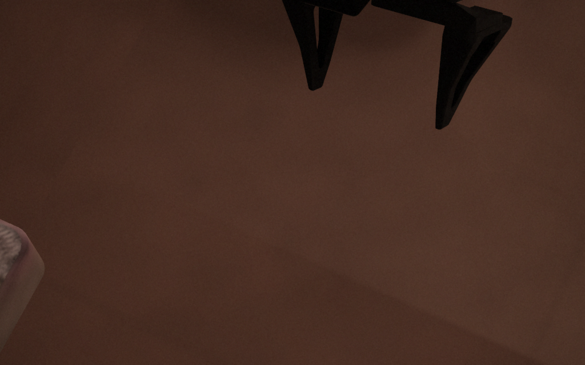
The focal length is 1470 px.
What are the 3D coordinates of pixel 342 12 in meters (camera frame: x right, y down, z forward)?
(0.028, -0.097, 0.836)

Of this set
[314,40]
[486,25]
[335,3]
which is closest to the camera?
[335,3]

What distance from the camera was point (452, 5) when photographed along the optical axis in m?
0.880

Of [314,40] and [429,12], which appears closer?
[429,12]

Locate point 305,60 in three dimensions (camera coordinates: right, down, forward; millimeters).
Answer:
(9, -79, 955)

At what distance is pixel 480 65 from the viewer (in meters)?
0.932

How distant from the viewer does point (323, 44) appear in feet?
3.188

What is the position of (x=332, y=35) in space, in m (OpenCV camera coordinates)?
(0.026, -0.098, 0.972)

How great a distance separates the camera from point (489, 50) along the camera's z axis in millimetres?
926

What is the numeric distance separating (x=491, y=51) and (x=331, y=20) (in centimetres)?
11.1

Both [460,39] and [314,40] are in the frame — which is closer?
[460,39]

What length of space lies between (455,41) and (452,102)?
0.200 ft

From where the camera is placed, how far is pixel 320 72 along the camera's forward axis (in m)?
0.971

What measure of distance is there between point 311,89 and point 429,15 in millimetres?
115

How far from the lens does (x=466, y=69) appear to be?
3.054 ft

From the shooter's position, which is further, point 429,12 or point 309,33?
point 309,33

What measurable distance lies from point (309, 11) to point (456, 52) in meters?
0.104

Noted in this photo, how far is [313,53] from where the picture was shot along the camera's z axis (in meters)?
0.955

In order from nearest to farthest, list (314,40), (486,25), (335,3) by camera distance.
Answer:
(335,3), (486,25), (314,40)

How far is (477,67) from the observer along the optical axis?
930 millimetres

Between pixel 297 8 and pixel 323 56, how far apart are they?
51 mm

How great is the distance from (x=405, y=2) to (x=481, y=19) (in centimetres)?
4.7

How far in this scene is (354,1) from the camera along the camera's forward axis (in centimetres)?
82.6
